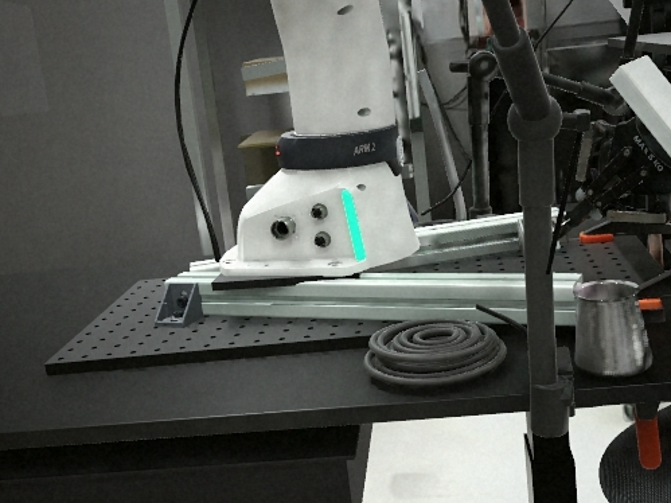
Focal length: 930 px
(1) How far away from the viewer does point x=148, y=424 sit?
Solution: Looks like 31.5 inches.
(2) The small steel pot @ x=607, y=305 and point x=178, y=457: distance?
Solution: It comes to 16.0 inches.
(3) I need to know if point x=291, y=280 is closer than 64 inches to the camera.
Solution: Yes
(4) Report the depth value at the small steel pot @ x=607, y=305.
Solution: It's about 29.2 inches away.
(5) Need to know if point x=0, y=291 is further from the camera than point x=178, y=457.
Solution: Yes
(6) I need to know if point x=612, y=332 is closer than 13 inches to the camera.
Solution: No
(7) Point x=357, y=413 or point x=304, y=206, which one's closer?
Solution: Point x=357, y=413 is closest.
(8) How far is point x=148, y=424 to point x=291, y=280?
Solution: About 9.3 inches.
